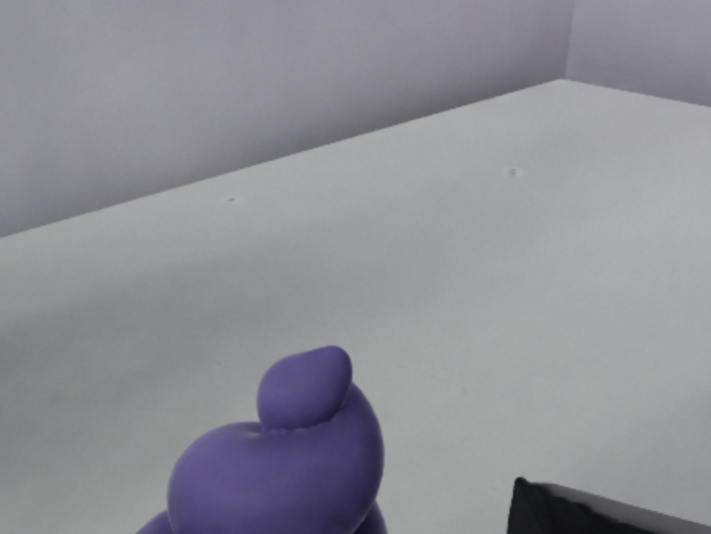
Give me the depth of the spot at column 288, row 254. I need it in millimetres. Answer: Roughly 363 mm.
I need to know: is the spot at column 588, row 101 over 300 mm from the camera? Answer: Yes.
How much distance separates the camera from the spot at column 567, row 515? I need it in millimetres. Answer: Roughly 80 mm.
in the picture how much farther away the spot at column 164, row 221 is than the spot at column 68, row 378
I need it in millimetres. Answer: Roughly 116 mm.
